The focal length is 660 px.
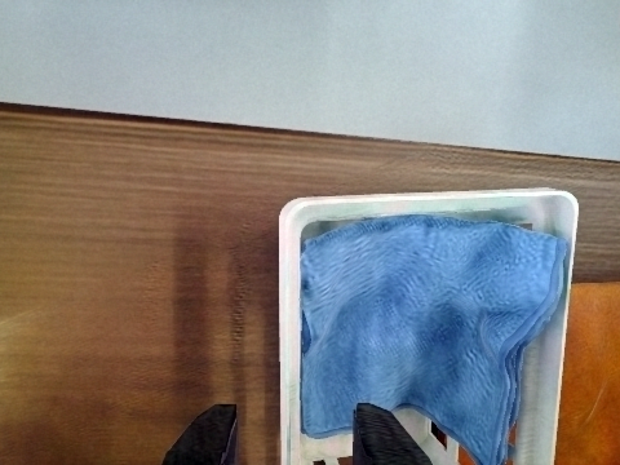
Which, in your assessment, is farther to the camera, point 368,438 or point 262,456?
point 262,456

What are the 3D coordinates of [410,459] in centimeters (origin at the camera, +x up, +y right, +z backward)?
(-5.6, 2.4, -16.2)

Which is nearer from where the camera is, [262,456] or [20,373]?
[20,373]

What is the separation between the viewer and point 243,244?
0.857ft

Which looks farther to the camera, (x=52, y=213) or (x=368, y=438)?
(x=52, y=213)

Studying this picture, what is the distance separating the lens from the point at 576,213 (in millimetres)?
219

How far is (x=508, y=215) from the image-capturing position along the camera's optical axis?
0.241 metres

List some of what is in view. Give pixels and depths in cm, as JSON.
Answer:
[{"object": "blue cloth", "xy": [428, 354], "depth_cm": 26.6}]

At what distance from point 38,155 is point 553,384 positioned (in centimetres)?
20.2

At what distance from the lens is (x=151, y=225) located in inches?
9.86

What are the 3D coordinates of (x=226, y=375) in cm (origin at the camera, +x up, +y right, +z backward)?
(-5.9, -3.5, -27.1)

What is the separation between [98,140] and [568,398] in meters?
0.226

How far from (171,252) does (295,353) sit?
70 millimetres

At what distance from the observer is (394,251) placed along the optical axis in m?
0.244

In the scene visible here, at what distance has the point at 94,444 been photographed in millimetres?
263

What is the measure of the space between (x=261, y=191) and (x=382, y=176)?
0.051 meters

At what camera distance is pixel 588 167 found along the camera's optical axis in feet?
0.958

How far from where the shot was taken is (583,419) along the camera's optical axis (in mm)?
297
